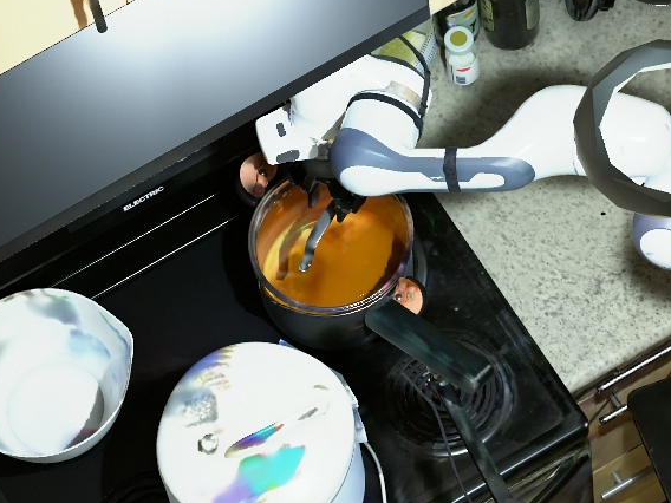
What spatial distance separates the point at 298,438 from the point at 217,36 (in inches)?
26.28

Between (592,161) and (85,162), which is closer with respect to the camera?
(592,161)

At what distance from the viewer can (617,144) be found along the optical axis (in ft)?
13.454

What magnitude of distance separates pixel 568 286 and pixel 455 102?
33.6 cm

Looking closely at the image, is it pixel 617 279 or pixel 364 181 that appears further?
pixel 617 279

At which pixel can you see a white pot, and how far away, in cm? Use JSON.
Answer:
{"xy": [58, 394], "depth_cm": 464.8}

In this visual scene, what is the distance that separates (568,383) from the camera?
465.2 cm

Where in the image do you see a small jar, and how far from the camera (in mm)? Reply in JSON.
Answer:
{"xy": [469, 72], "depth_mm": 4812}

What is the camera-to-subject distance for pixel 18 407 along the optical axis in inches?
182.85

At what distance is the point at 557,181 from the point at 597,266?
14.5 centimetres

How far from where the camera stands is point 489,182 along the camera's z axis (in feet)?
13.617

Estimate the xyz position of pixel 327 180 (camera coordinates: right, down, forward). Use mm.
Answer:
(-10, -94, 4400)

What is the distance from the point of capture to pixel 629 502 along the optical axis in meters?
5.266

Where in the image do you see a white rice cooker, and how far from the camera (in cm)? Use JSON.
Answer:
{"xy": [248, 399], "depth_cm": 434.4}

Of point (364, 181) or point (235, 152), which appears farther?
point (235, 152)

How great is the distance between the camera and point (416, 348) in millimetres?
4151

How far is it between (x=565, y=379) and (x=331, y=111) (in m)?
0.638

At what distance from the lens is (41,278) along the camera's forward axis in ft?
15.426

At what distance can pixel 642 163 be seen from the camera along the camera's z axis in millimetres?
4107

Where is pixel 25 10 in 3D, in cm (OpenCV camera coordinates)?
(-34.5, -26.9, 373.1)
